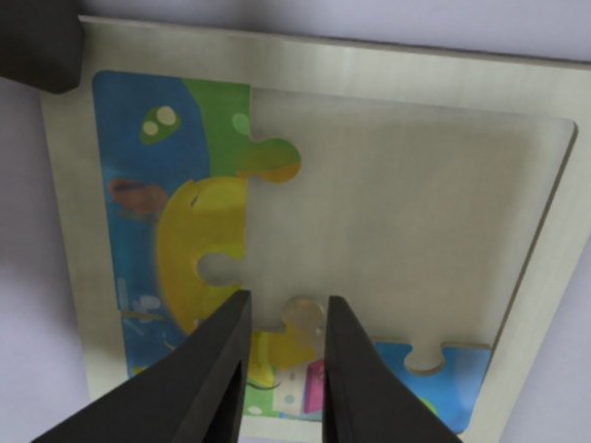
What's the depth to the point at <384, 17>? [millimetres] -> 96 millimetres
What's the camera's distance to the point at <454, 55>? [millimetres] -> 96 millimetres
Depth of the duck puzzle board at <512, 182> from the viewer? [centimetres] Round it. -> 11 centimetres
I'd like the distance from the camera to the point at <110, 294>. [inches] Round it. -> 5 inches
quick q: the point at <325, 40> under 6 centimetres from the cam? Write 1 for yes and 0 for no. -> 0
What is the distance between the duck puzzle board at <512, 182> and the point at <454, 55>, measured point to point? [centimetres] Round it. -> 3 centimetres
